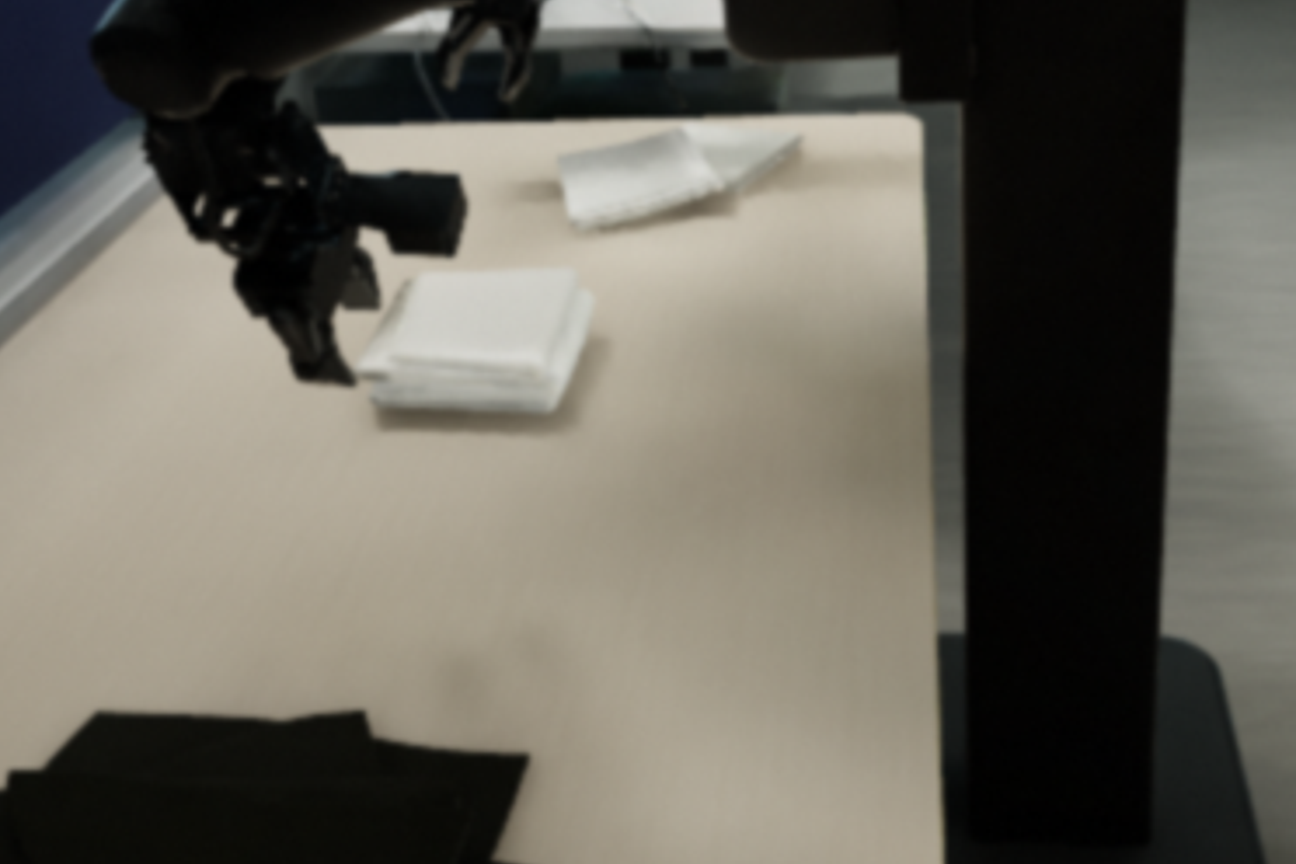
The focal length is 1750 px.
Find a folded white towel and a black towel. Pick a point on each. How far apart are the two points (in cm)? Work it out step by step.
Folded white towel: at (628, 175), depth ~ 193.0 cm
Black towel: at (391, 796), depth ~ 98.0 cm
Offset across the image ~ 39.8 cm
Depth offset = 193.0 - 98.0 = 95.0 cm
Straight-line distance = sqrt(offset across the image**2 + depth offset**2) = sqrt(39.8**2 + 95.0**2) = 103.0 cm
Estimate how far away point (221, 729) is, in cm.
110.1
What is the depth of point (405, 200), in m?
1.092
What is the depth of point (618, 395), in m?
1.506
